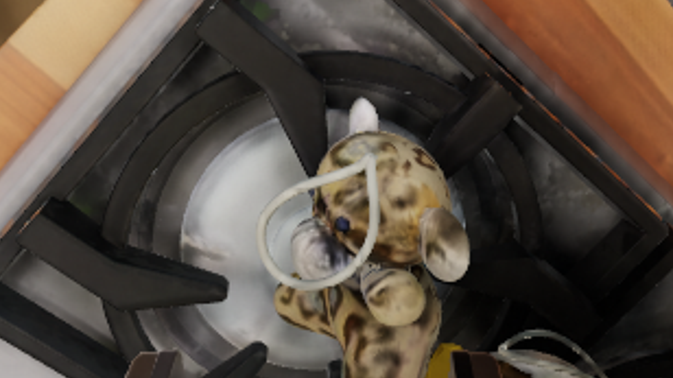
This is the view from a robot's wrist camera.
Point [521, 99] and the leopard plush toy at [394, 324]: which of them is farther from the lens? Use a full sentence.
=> Given point [521, 99] and the leopard plush toy at [394, 324], the farther one from the lens is point [521, 99].
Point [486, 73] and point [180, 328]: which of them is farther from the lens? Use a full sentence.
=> Given point [486, 73] and point [180, 328], the farther one from the lens is point [180, 328].
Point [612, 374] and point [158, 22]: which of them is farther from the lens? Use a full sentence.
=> Given point [612, 374] and point [158, 22], the farther one from the lens is point [612, 374].
